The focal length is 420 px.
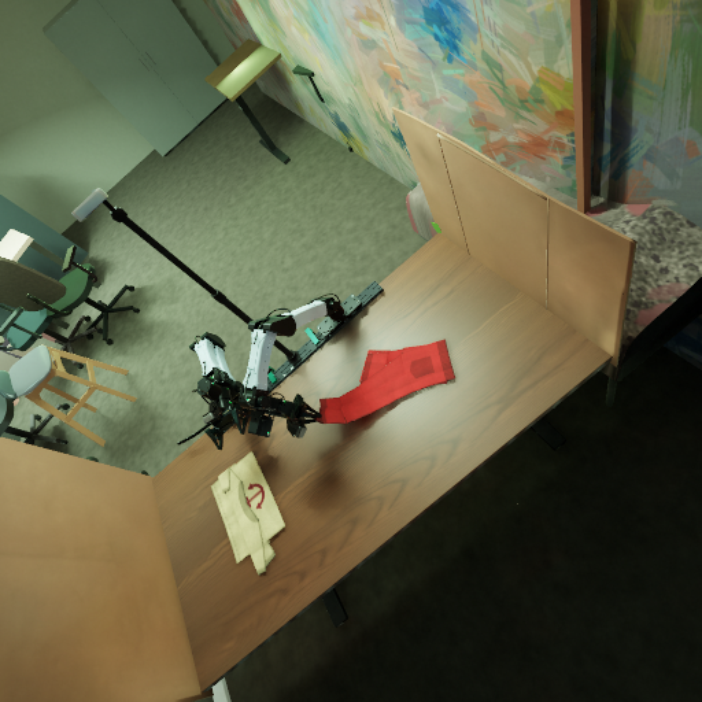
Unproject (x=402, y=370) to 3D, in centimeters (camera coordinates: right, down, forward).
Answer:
(17.9, 6.9, 145.0)

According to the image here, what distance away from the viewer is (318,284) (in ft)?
9.657

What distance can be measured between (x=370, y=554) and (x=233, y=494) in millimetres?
570

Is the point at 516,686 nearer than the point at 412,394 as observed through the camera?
No

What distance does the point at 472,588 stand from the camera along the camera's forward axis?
1713 mm

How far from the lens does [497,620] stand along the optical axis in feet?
5.346

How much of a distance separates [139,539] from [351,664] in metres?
1.052

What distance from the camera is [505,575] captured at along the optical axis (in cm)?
168.5

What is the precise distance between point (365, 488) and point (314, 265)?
2.055 m

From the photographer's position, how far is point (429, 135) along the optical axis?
115.3 centimetres

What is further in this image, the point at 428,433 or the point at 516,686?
the point at 516,686

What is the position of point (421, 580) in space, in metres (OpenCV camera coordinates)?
(0.306, 0.995, 1.808)

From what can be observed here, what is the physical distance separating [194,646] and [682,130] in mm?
2043

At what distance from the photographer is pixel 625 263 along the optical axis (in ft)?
2.772

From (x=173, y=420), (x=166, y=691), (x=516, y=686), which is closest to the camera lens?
(x=166, y=691)

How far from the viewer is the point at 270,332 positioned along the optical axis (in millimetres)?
1275

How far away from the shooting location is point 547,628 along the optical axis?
1552 millimetres

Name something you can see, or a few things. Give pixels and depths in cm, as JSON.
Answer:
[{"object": "red folded cloth", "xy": [405, 369], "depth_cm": 144.6}]
